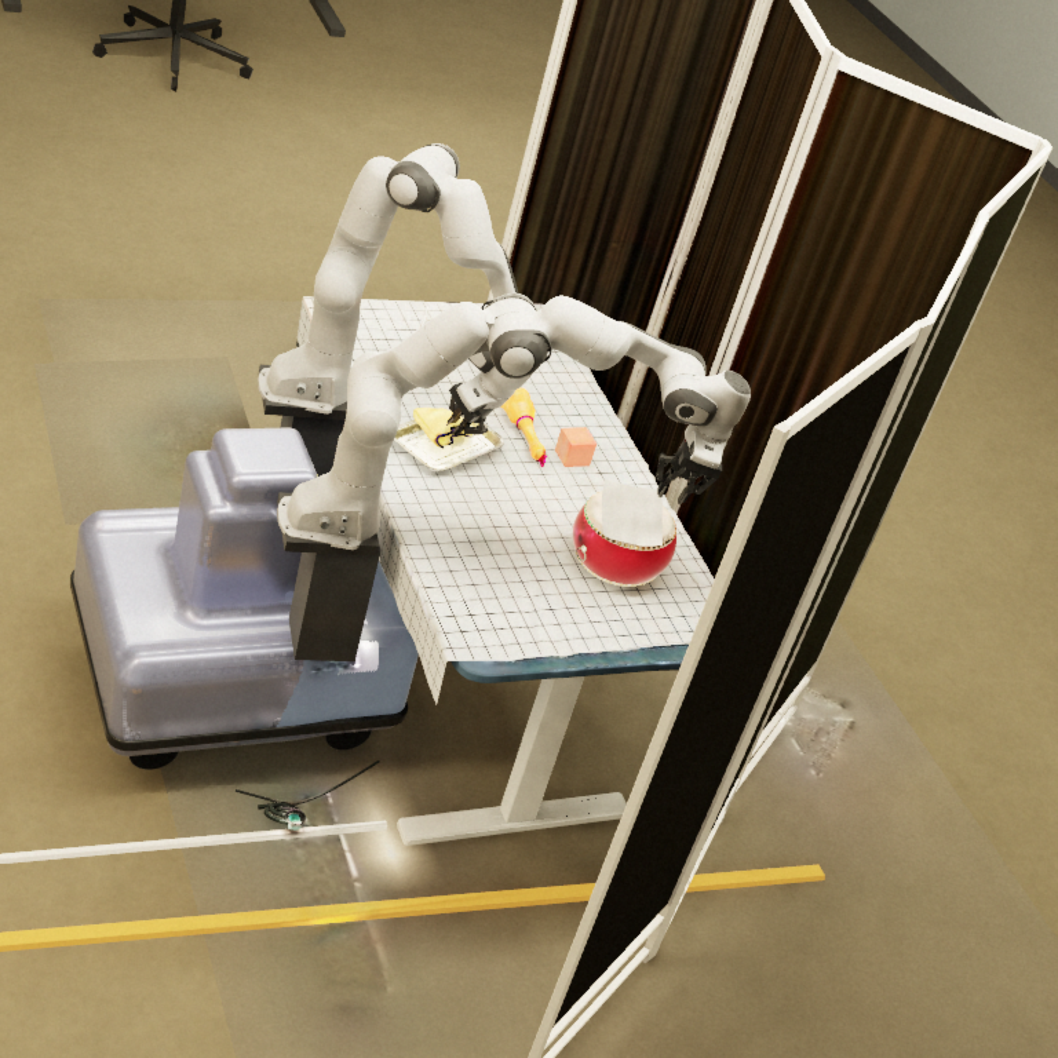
Prompt: In the real world, how wide is the orange red cube?
Response: 0.10 meters

Prompt: Distance of the yellow cloth @ (440,433) from the lens?
Response: 4.06 meters

Prompt: Compute the depth of the orange red cube in camera coordinates.
Response: 4.15 meters

